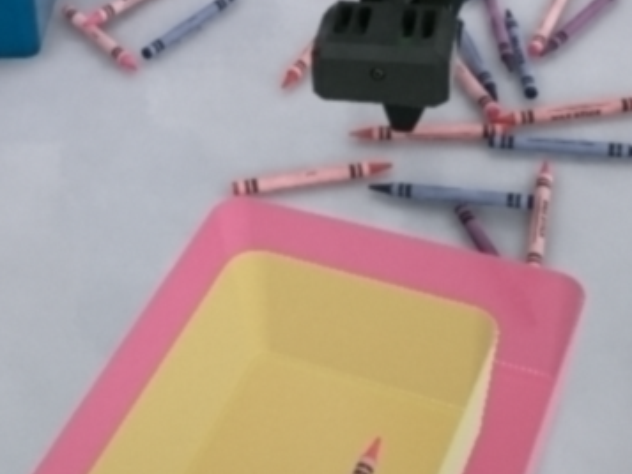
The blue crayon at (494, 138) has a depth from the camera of thirty-one inches.
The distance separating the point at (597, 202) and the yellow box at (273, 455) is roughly ten inches.
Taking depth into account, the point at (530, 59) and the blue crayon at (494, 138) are four inches apart.
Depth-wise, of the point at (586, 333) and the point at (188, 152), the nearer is the point at (586, 333).
